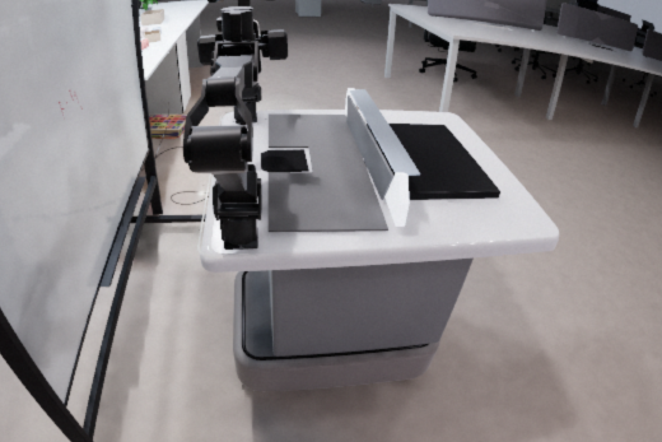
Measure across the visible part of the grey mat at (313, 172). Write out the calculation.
True size: about 24.2 cm
Edges: (268, 172), (367, 172)
Size in pixels = 367 - 268 = 99 px
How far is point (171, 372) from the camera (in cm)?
138.2
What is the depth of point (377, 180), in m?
0.94
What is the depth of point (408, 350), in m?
1.26
